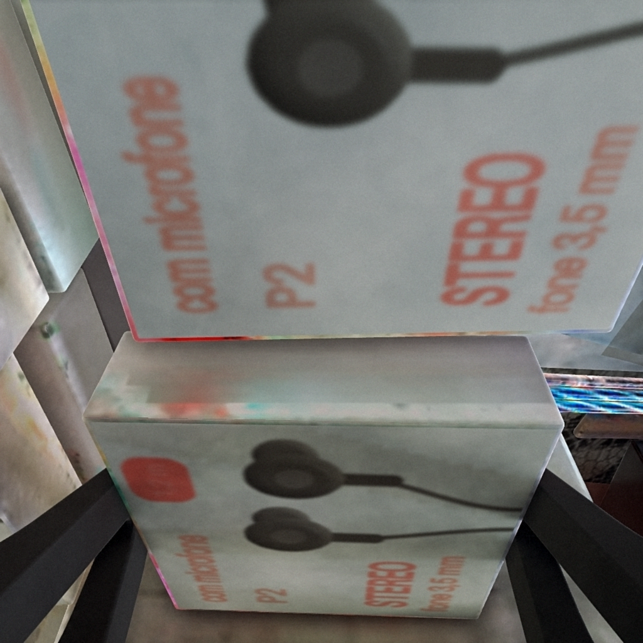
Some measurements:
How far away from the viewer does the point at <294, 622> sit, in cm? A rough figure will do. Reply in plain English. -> 13 cm, roughly.
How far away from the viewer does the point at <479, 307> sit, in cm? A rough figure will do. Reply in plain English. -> 7 cm, roughly.
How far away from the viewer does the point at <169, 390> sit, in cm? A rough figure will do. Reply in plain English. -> 8 cm, roughly.
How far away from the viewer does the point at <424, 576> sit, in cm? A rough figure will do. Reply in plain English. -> 11 cm, roughly.
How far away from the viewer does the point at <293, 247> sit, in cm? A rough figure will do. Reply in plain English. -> 7 cm, roughly.
